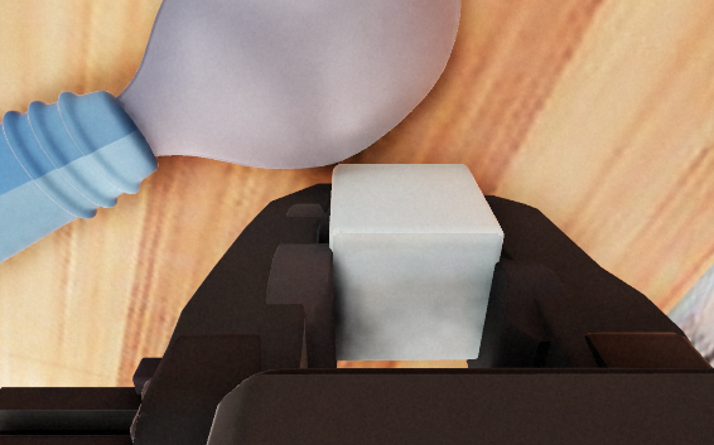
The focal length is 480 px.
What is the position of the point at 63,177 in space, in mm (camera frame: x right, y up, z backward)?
(-47, 7, -76)

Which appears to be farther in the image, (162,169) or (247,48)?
(162,169)

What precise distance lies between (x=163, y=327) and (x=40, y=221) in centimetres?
3.5

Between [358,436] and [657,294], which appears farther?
[657,294]

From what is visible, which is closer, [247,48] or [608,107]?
[247,48]

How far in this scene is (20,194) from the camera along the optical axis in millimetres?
79

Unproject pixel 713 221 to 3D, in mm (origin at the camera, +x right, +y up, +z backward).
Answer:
(69, 0, -94)

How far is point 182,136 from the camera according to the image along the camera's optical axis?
0.07m

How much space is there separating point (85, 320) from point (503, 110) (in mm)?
96

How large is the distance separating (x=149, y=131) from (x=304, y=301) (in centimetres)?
3.8

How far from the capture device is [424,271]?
0.07 meters

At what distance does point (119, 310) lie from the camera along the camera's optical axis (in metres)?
0.10

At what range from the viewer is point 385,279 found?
0.225 ft

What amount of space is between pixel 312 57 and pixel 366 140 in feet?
0.05

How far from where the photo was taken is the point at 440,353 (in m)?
0.08

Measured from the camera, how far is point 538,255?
7.0cm

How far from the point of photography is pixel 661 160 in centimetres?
8.7

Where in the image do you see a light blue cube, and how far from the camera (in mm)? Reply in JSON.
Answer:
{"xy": [423, 245], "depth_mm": 66}
